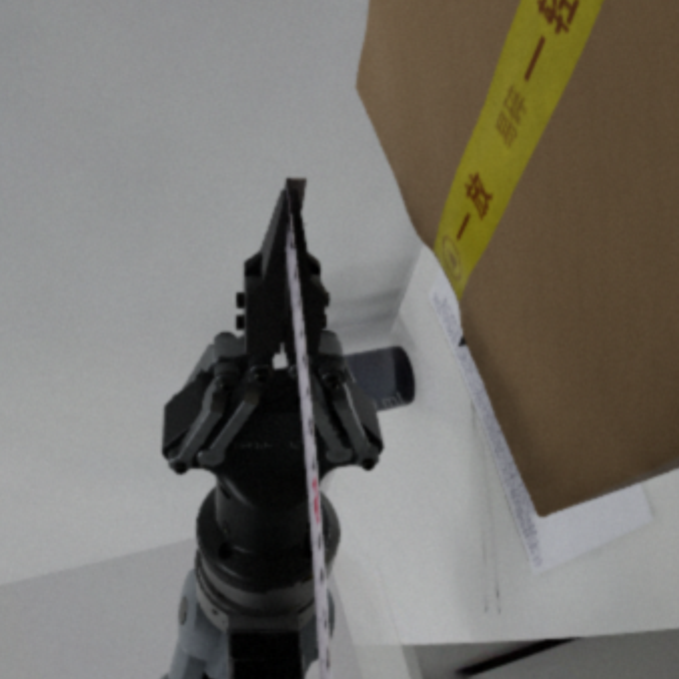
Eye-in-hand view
Tell me the distance between the camera and point (411, 189). I need it in centimeters. Return JSON.

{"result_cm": 19.6}

Which is at less depth: point (237, 649) or point (371, 83)? Return JSON.

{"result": "point (371, 83)"}

How far apart are point (371, 83) and point (411, 189) in real space, point to point? I need it in centimeters. Return JSON.

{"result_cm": 4.1}

Is point (471, 277) set back farther from the camera than point (365, 407)? Return JSON.

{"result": false}

What's the camera depth reading for point (617, 409)? I need it in centimeters. Return JSON.

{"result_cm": 12.5}

Give me the depth of point (543, 523). I need it in centimeters. Return JSON.

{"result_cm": 54.3}

Distance, point (471, 277) to point (543, 523)? I need it in centimeters. Return JSON.

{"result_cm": 43.1}

